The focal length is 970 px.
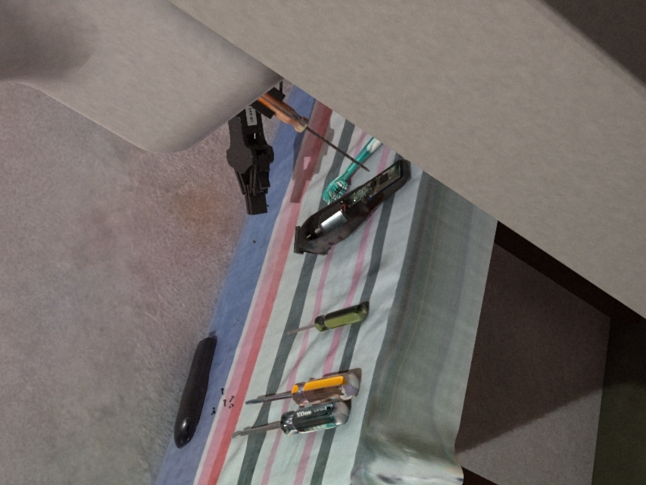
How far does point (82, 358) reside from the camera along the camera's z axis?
3.496 ft

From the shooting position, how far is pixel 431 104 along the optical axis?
54.4cm

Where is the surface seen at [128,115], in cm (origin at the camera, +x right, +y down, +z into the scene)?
(-12.8, -8.3, 64.1)

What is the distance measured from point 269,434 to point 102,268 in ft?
1.036

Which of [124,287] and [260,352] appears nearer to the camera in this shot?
[260,352]

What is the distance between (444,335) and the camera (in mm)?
853

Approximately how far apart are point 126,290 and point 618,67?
0.747m

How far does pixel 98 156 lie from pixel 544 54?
2.479 feet

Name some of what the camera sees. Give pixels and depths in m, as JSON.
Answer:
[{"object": "large screwdriver", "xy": [327, 394], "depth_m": 0.826}, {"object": "orange screwdriver", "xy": [267, 99], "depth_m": 0.871}, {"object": "flat head screwdriver", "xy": [335, 418], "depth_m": 0.803}, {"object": "black hair clipper", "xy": [351, 210], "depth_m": 0.973}, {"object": "black clipper cover", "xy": [201, 354], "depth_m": 1.112}]

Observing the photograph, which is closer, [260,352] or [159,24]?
[159,24]

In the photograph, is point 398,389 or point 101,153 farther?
point 101,153

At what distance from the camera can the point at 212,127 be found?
2.125ft

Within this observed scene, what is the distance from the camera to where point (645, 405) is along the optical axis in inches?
57.49

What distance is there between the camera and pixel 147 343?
1114mm

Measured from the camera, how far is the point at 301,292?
3.298 ft

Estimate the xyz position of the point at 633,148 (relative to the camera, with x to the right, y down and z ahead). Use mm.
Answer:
(172, -52, 534)

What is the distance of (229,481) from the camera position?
931 mm

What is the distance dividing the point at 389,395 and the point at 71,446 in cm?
40.5
